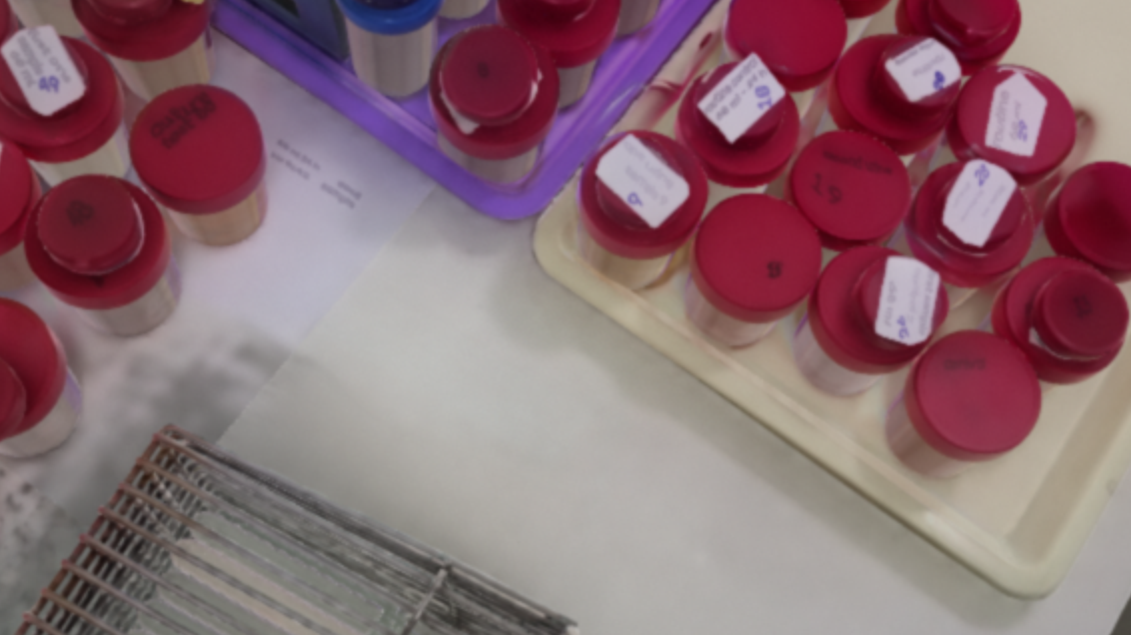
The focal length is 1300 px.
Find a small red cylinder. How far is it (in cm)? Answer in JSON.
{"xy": [480, 80], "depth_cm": 53.7}
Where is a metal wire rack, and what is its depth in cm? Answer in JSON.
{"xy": [540, 628], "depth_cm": 42.7}
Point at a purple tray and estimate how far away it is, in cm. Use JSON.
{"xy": [602, 112], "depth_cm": 60.0}
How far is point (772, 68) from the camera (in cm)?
57.7
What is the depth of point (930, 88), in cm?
56.1
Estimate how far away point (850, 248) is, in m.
0.549
